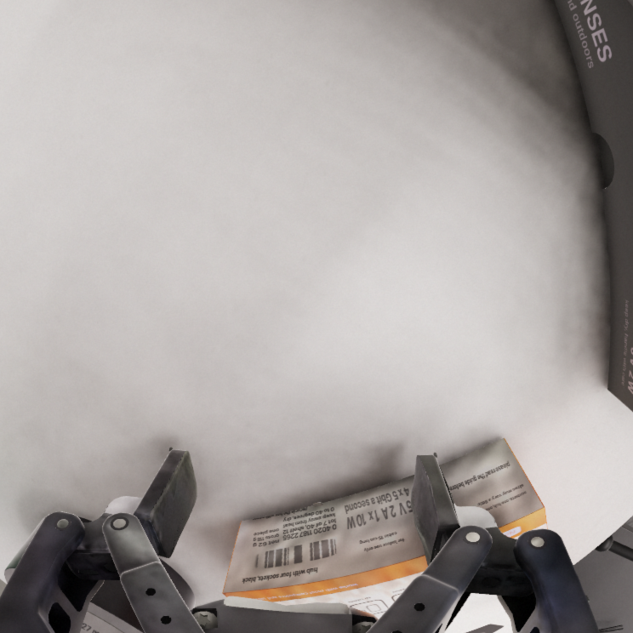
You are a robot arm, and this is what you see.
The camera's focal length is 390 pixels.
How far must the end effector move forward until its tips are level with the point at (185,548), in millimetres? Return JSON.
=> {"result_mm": 5}
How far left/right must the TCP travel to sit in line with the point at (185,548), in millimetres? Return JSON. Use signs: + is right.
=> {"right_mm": -68}
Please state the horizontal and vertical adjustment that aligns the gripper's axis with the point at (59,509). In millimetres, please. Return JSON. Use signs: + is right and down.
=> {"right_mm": -152, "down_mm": 72}
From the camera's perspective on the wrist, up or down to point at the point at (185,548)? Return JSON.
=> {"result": "down"}
